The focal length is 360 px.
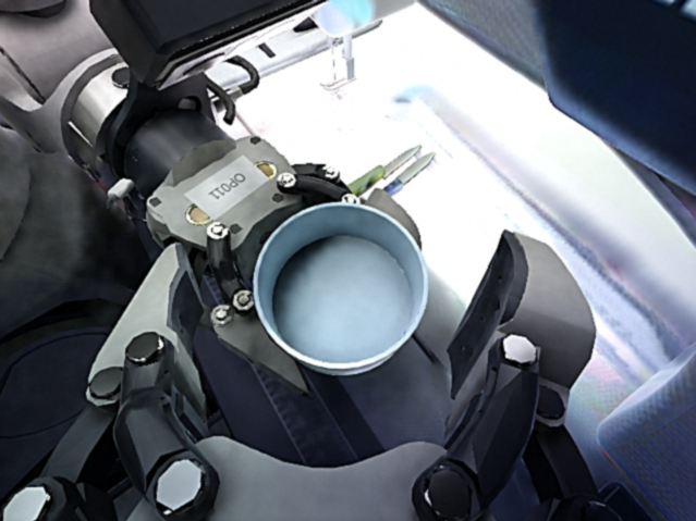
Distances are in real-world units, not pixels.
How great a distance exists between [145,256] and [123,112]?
26.0cm

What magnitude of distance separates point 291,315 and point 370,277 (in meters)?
0.041

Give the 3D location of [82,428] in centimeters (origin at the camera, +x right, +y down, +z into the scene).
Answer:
(-5.9, 3.7, 7.9)

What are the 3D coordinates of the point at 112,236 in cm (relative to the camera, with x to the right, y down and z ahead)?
(-21.3, -2.2, 32.4)

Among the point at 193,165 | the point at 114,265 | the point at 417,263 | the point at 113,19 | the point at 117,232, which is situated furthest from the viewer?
the point at 117,232

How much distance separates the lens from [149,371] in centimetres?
7.4

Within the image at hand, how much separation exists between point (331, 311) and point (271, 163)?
0.273ft

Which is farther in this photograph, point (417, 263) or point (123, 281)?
point (123, 281)

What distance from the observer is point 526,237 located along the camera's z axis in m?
0.093

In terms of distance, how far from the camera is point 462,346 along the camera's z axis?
0.405 ft

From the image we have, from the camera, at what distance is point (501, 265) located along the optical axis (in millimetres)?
95

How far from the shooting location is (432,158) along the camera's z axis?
28.1 cm

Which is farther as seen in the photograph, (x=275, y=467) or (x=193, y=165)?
(x=193, y=165)

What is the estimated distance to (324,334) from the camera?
16.1cm

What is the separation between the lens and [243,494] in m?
0.061

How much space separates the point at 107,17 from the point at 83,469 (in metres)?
0.111

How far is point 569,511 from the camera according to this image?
0.222 feet
